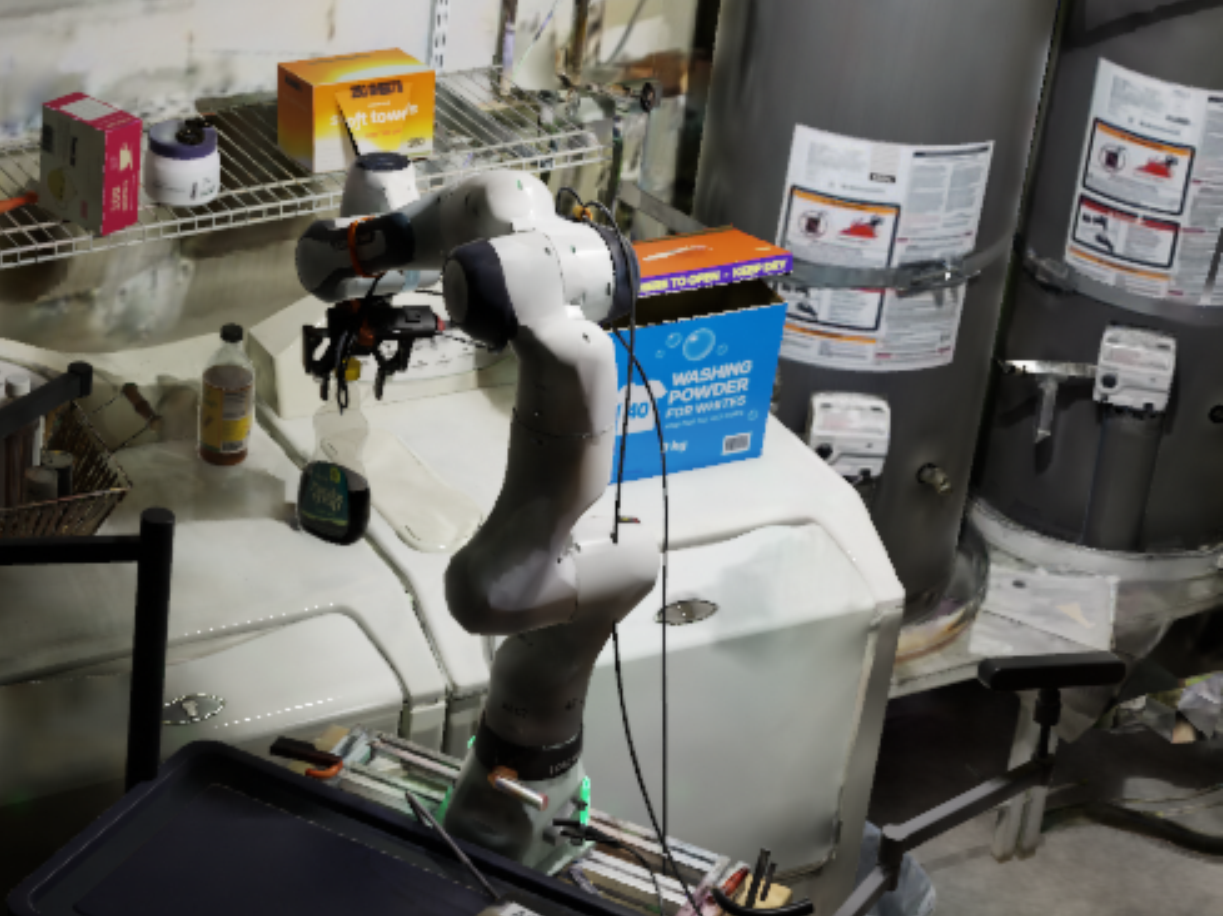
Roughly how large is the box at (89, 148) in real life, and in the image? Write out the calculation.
Actual size ≈ 16.5 cm
Opposite edges: (86, 227), (92, 97)
Size in pixels = √((92 − 86)² + (227 − 97)²) = 130 px
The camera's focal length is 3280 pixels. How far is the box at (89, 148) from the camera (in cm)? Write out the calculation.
Distance from the camera = focal length × actual size / size in pixels = 3280 × 16.5 / 130 = 416.3 cm
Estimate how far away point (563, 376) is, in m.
3.44
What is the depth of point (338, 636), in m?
4.04
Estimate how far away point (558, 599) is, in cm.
354.4
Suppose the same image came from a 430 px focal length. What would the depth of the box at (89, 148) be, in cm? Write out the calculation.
Distance from the camera = focal length × actual size / size in pixels = 430 × 16.5 / 130 = 54.6 cm
